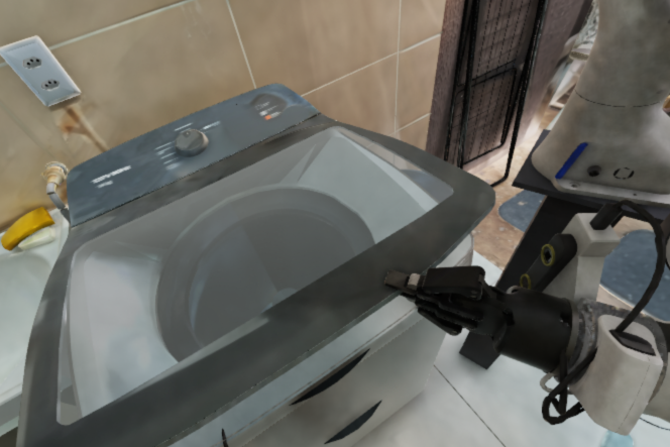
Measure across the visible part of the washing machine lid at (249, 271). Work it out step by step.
Physical span ≈ 66.9 cm
Opposite edges: (22, 386), (458, 167)
Span in pixels = √((458 - 22)² + (386 - 167)²) = 488 px
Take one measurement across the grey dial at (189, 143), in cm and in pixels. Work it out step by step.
Physical span ≈ 7.5 cm
Opposite edges: (174, 143), (207, 143)
Span in pixels = 207 - 174 = 33 px
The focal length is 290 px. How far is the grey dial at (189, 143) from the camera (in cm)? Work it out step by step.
Depth = focal length · physical span / span in pixels = 290 · 7.5 / 33 = 65.9 cm
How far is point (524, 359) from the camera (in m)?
0.284
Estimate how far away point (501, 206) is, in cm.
173.2
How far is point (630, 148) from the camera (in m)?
0.450
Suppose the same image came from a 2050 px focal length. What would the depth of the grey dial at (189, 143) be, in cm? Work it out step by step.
Depth = focal length · physical span / span in pixels = 2050 · 7.5 / 33 = 465.9 cm
